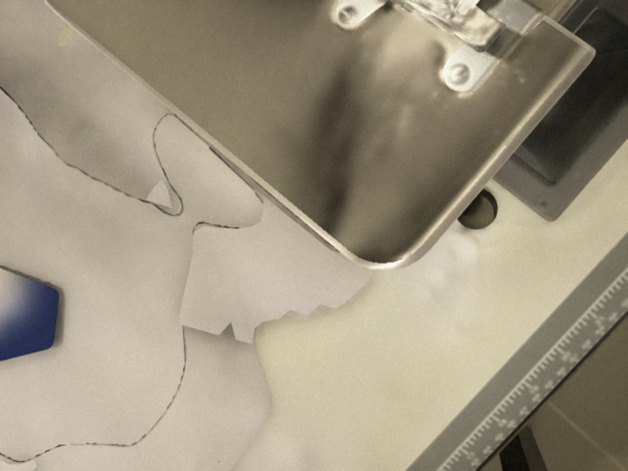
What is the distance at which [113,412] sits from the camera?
1.120 ft

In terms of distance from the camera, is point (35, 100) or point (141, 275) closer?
point (141, 275)

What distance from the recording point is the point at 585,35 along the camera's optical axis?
1.216 ft

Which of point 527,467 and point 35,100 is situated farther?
point 527,467

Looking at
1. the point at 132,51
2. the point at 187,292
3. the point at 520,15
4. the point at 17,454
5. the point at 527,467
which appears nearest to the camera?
the point at 520,15

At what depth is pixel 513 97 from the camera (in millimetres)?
208

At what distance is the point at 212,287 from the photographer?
12.84 inches

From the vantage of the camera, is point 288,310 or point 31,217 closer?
point 288,310

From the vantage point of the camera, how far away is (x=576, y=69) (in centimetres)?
20.3

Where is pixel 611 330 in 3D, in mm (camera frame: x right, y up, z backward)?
(163, -52, -316)

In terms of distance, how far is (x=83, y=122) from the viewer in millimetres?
367

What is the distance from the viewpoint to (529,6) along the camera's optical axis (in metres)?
0.206

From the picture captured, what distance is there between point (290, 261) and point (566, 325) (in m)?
0.151

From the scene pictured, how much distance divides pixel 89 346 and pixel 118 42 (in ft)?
0.613

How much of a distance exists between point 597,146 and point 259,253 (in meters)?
0.186

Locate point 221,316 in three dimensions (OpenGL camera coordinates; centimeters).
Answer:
(-5.3, -4.6, -32.9)

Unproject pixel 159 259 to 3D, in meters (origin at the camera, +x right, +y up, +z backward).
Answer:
(-0.091, -0.014, -0.337)

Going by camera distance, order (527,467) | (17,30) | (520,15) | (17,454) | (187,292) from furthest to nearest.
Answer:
1. (527,467)
2. (17,30)
3. (17,454)
4. (187,292)
5. (520,15)

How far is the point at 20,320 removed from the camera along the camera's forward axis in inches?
13.90

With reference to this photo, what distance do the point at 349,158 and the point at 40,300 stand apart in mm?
232

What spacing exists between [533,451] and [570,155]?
69.9 cm

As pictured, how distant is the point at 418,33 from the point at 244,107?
7.4 centimetres

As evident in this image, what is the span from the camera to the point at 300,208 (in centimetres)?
22.7
